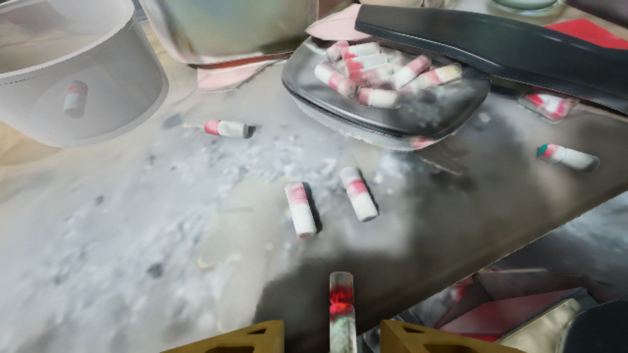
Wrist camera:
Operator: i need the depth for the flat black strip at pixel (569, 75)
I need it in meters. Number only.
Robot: 0.120
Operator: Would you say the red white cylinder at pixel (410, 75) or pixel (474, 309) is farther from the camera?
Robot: pixel (474, 309)
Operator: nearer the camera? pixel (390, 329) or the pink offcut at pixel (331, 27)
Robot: pixel (390, 329)
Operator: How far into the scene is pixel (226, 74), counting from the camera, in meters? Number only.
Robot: 0.163
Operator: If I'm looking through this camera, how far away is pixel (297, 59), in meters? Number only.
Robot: 0.150
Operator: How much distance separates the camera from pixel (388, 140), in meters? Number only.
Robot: 0.112
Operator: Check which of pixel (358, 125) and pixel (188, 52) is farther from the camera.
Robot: pixel (188, 52)
